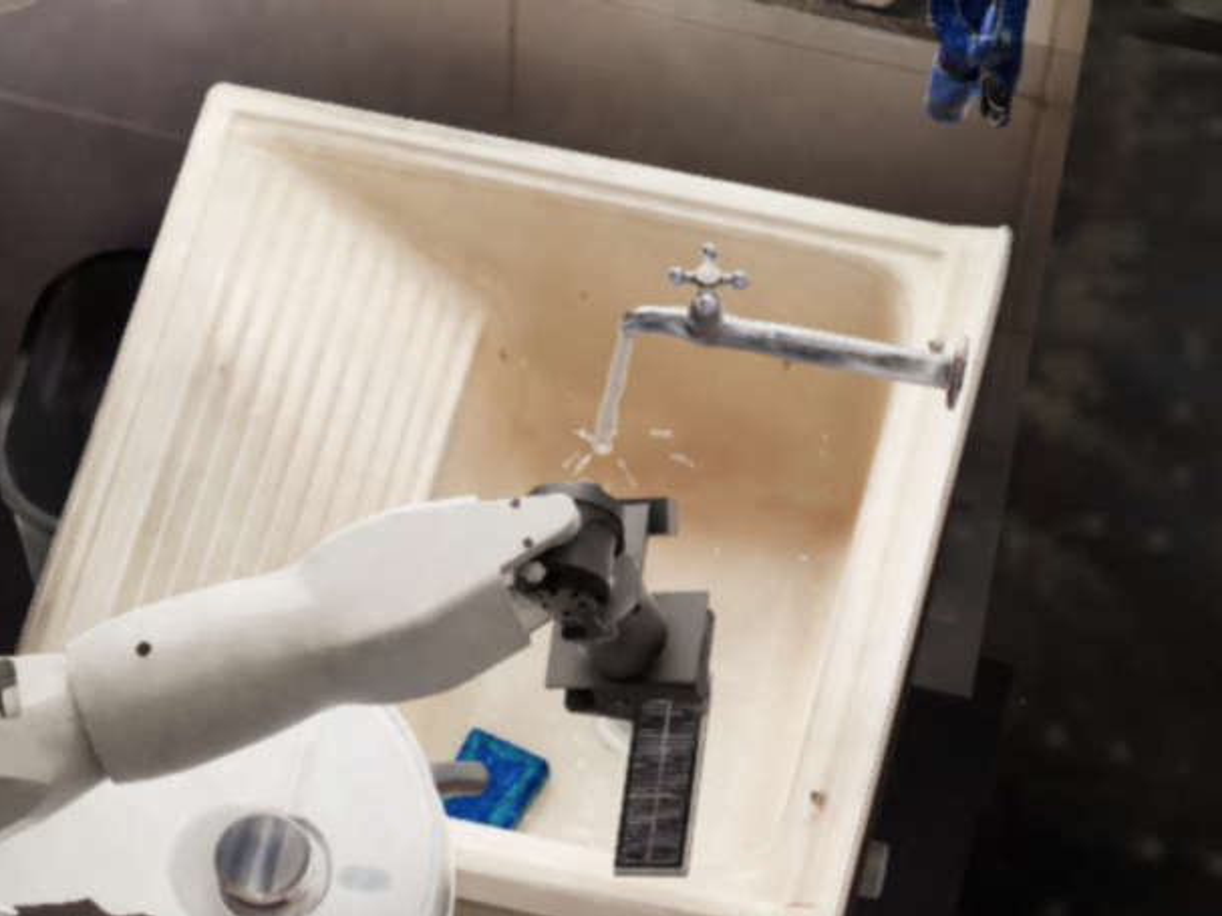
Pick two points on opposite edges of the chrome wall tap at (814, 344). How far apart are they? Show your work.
Physical size ≈ 22.1 cm
Edges: (632, 308), (964, 374)
Size in the image = √((964 − 632)² + (374 − 308)²) = 338 px
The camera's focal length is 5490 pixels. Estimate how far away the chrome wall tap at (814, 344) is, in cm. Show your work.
Depth = focal length × physical size / size in the image = 5490 × 22.1 / 338 = 359.0 cm
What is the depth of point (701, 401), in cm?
406.7
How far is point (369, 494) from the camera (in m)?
3.899
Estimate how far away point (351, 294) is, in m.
3.948
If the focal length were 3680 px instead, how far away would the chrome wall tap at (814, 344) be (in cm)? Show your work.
Depth = focal length × physical size / size in the image = 3680 × 22.1 / 338 = 240.6 cm
